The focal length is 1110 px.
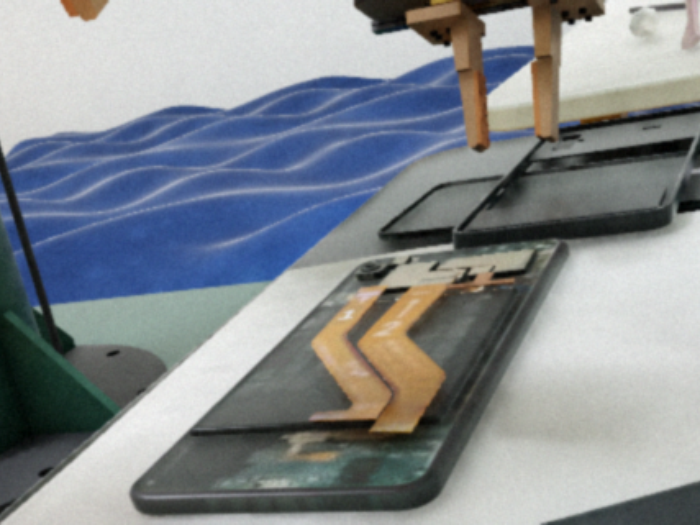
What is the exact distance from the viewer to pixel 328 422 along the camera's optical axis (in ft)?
0.90

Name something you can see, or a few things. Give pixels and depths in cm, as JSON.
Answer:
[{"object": "orange flex cable", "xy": [397, 355], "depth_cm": 30.7}, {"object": "pale pink strip", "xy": [692, 10], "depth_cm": 71.3}]

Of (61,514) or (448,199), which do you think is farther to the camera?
(448,199)

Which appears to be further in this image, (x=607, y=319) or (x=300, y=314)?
(x=300, y=314)

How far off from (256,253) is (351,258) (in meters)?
0.73

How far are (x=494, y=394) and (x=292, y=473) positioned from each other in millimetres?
60

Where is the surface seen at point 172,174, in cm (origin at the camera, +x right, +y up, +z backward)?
(-26.7, 13.2, -166.7)

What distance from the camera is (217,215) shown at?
133.0cm

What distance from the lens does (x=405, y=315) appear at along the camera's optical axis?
337mm

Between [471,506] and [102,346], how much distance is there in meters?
0.48

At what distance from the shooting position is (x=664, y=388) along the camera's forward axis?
270 millimetres

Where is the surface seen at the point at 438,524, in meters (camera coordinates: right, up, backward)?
(0.019, -0.055, -0.233)

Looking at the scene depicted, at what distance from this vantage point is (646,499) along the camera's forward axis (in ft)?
0.66

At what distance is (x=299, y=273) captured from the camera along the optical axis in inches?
17.62

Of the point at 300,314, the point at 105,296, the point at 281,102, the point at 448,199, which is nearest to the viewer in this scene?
the point at 300,314

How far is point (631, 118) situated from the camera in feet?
1.82

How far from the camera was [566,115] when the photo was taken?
2.189 feet

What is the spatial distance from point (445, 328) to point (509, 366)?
0.03 meters
